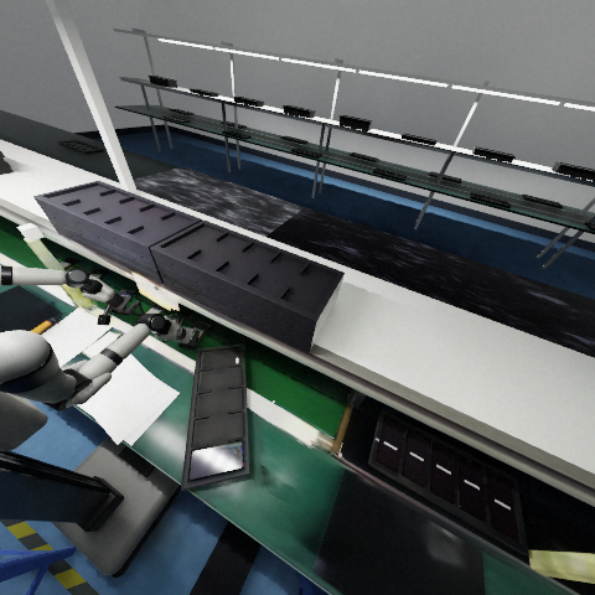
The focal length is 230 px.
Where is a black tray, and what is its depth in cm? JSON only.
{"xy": [226, 363], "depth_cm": 99.7}
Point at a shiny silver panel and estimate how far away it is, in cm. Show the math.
Position in the image: (223, 455)
Edge pixels: (191, 465), (242, 455)
Apparent span = sqrt((242 - 191)^2 + (465 - 455)^2) = 52 px
Real span ≈ 16.2 cm
Distance = focal length * real span / apparent span = 230 * 16.2 / 52 = 71.7 cm
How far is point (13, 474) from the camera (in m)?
0.617
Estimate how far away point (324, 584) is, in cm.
61.4
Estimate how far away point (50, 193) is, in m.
0.752
